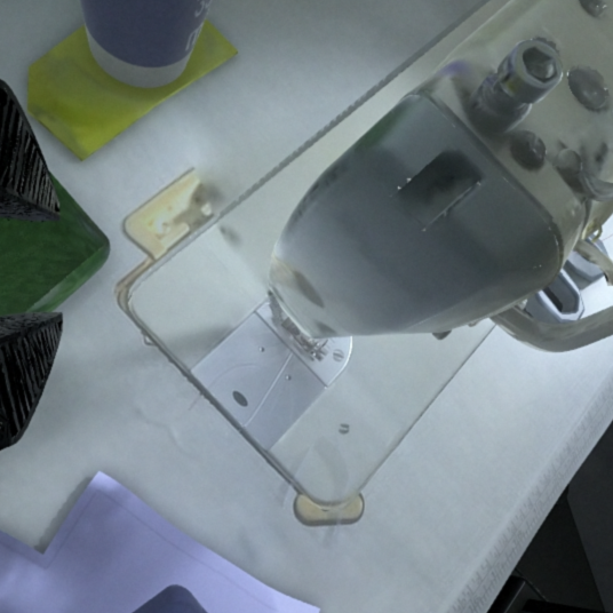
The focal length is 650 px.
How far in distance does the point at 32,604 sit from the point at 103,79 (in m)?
0.295

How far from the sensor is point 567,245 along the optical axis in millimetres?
200

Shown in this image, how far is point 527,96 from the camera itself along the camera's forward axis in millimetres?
179

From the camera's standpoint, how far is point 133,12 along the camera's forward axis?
33.1cm

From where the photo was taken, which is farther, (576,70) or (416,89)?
(576,70)

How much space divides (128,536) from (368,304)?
0.182 m

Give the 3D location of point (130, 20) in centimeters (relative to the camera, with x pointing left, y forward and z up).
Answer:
(9.1, 33.7, 14.8)

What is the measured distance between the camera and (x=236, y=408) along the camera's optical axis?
36.6 centimetres

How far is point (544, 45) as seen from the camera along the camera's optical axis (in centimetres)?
17.9

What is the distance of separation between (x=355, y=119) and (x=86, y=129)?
0.181 meters

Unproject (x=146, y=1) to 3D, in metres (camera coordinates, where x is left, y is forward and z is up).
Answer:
(0.079, 0.323, 0.151)

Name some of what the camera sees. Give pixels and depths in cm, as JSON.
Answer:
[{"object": "white sewing machine", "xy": [339, 257], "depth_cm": 23.5}, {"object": "purple pen cup", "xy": [140, 37], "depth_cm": 35.0}]

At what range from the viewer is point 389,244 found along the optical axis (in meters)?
0.209

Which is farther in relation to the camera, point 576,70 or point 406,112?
point 576,70

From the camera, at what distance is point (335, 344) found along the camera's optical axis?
39.9 cm

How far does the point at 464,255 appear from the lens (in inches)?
7.53

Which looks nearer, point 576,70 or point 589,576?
point 576,70

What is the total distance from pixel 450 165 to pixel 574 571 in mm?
904
